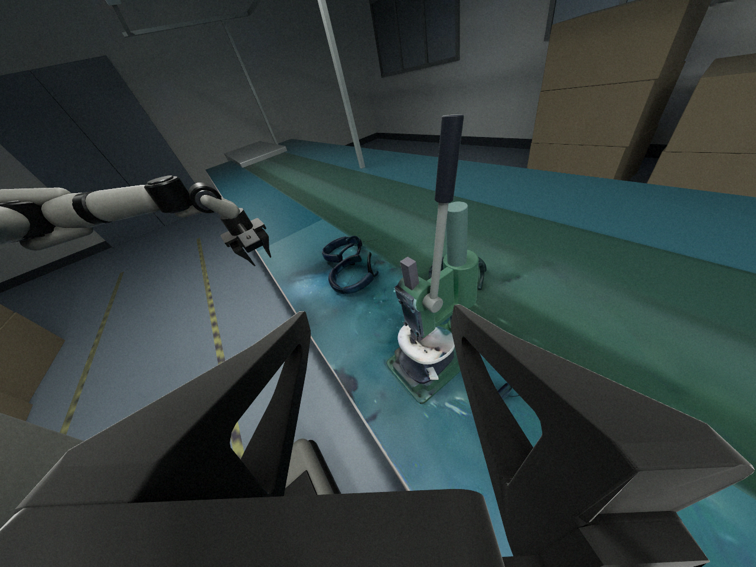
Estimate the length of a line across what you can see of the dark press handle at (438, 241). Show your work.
Real size ≈ 24.6 cm
Edges: (430, 311), (453, 114)
Size in the image = √((453 - 430)² + (311 - 114)²) = 198 px
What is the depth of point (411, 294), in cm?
38.9
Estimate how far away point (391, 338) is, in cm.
62.6
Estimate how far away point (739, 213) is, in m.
0.69
